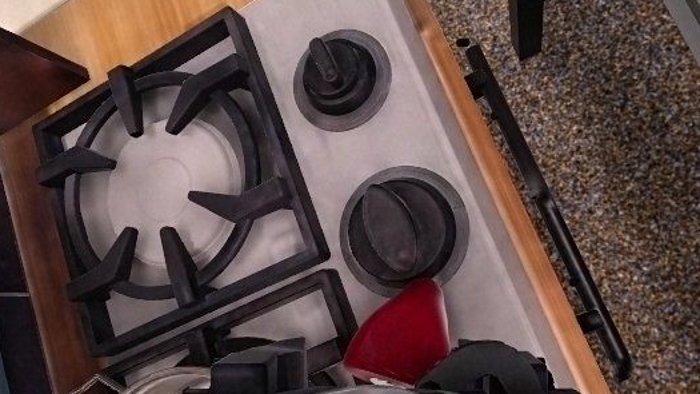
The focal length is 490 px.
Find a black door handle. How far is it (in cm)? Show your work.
Position in the image: (563, 241)
Edges: (465, 52), (624, 380)
Size in pixels = sqrt((624 - 465)**2 + (380 - 52)**2) = 365 px
Actual size ~ 20.1 cm
Distance from the camera = focal length * actual size / size in pixels = 490 * 20.1 / 365 = 27.0 cm
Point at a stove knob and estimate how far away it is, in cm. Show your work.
Position in the image: (354, 68)
Edges: (337, 116), (341, 38)
Size in pixels = sqrt((341 - 337)**2 + (116 - 38)**2) = 78 px
Actual size ~ 3.3 cm
Distance from the camera = focal length * actual size / size in pixels = 490 * 3.3 / 78 = 20.7 cm
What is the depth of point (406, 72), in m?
0.224
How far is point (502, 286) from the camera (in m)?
0.204
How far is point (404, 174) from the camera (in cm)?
21.8
